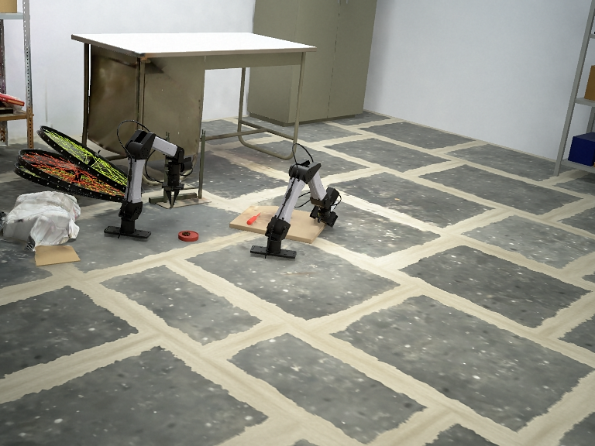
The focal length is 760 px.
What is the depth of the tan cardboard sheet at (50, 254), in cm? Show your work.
Physical span: about 16.2 cm
Opposite edges: (34, 256), (75, 251)
Apparent span = sqrt((75 - 34)^2 + (256 - 251)^2) = 41 px
Distance from the camera = focal length * physical span / apparent span = 760 * 16.2 / 41 = 300.3 cm
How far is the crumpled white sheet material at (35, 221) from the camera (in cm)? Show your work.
Physical span: about 28.4 cm
Opposite edges: (5, 221), (75, 221)
Apparent span = 75 - 5 = 70 px
Distance from the camera = focal length * physical span / apparent span = 760 * 28.4 / 70 = 308.3 cm
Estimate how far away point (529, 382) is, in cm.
254.3
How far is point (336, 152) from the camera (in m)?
5.212
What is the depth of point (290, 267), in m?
3.258
